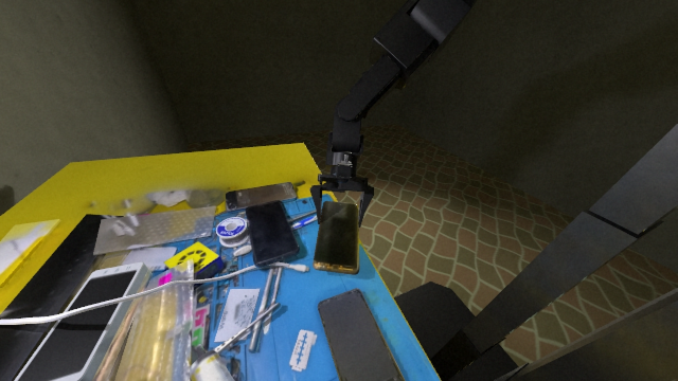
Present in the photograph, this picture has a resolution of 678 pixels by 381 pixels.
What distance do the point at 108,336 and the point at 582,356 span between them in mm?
577

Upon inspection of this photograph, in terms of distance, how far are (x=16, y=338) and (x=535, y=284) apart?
69.3cm

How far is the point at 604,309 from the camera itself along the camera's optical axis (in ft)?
3.672

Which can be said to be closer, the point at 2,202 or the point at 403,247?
the point at 2,202

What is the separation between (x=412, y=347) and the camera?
0.947ft

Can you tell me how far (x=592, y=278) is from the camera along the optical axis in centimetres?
127.3

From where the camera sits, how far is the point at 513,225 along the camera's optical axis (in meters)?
1.618

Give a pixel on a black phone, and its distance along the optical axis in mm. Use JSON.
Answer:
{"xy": [265, 245], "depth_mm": 387}

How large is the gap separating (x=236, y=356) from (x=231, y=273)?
12.0 centimetres

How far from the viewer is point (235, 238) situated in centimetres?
40.4

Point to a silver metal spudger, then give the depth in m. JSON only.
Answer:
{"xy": [250, 329], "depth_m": 0.287}

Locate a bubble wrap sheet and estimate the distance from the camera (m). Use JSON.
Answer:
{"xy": [125, 237], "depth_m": 0.389}

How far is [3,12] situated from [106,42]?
648 millimetres

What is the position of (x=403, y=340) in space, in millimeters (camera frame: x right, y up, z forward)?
(92, -214, 295)

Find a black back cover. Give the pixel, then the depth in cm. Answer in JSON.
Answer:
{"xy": [356, 344], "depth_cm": 27.9}

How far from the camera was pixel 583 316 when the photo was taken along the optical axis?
42.50 inches

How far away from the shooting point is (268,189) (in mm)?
547

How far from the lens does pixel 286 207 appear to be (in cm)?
50.6

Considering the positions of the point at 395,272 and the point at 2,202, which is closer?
the point at 2,202

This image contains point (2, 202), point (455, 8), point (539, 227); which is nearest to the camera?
point (455, 8)

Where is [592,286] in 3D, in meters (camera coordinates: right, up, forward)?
(1.513, -0.572, 1.231)
